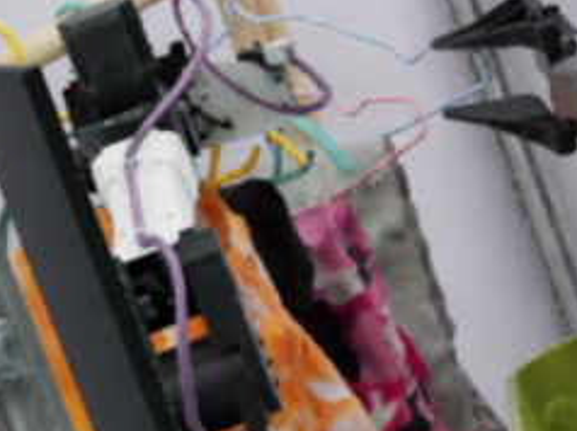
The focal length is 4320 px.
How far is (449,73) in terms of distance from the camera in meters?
3.850

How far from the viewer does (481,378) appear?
3.848 meters

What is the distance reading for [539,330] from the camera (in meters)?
3.891

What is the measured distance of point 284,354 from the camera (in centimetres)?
315.7

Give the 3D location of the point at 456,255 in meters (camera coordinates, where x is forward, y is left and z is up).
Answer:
(3.841, -0.150, -0.036)

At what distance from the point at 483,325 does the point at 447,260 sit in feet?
0.230

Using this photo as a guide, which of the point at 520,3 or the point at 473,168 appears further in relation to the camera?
the point at 473,168

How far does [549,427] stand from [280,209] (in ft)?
1.134

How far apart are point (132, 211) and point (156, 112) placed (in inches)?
5.30

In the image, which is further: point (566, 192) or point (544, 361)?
point (566, 192)

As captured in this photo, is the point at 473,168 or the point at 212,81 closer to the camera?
the point at 212,81

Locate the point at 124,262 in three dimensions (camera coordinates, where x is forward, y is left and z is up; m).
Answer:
(2.745, 0.104, -0.030)

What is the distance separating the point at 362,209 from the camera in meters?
3.437

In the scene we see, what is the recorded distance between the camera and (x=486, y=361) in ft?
12.638

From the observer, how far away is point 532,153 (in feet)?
12.672

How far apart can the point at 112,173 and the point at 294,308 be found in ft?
1.464

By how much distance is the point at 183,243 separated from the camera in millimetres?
2735
